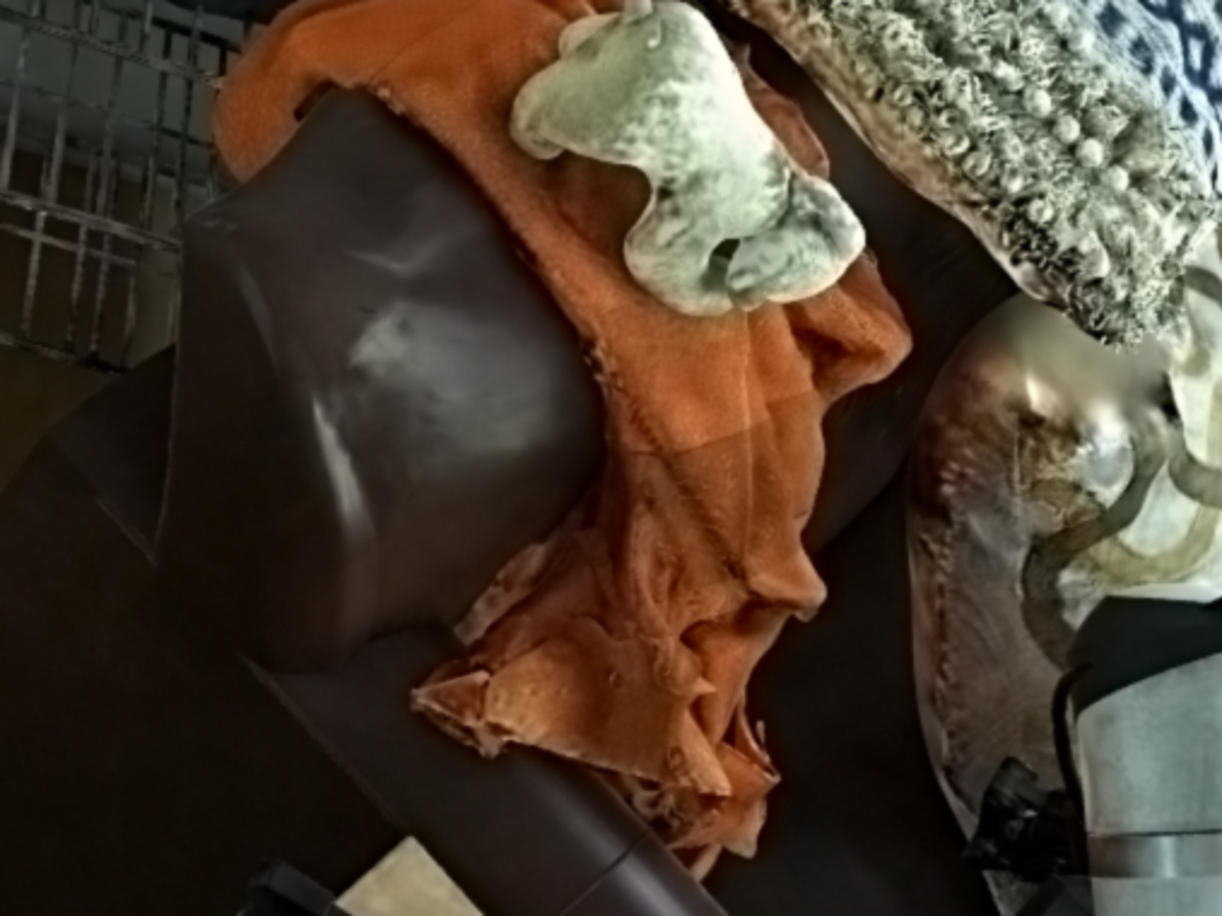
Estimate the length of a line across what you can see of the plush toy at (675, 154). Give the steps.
True span: about 17.3 cm
Edges: (566, 28), (800, 298)
Span in the image = sqrt((800 - 566)^2 + (298 - 28)^2) = 357 px
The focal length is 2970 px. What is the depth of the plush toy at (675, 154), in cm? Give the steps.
Distance = focal length * true span / span in the image = 2970 * 17.3 / 357 = 143.9 cm
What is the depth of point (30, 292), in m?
2.257
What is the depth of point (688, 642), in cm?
152.1
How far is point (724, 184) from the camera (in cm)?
139.0
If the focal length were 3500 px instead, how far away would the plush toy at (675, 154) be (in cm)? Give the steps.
Distance = focal length * true span / span in the image = 3500 * 17.3 / 357 = 169.6 cm
